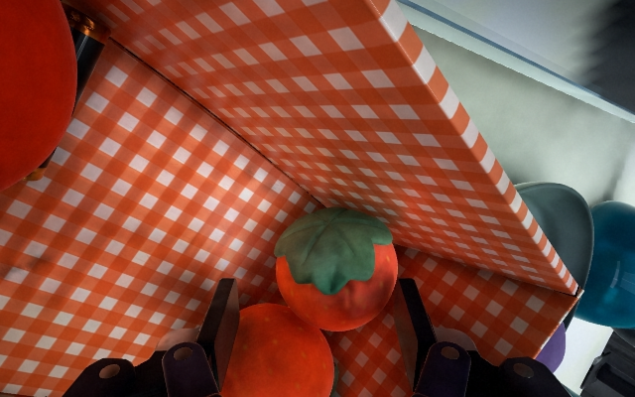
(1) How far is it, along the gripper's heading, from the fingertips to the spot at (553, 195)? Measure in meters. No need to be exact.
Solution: Roughly 0.11m.
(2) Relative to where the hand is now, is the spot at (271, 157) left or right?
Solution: Left.
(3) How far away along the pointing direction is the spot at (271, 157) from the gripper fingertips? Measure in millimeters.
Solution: Roughly 13mm.
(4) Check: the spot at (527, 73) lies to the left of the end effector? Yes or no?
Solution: No.
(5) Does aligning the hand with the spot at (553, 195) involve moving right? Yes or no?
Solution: Yes.
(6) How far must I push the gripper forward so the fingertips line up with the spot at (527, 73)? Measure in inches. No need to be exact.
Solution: Roughly 2in.
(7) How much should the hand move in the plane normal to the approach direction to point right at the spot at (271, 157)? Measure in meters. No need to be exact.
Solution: Left: 0.02m / up: 0.05m.
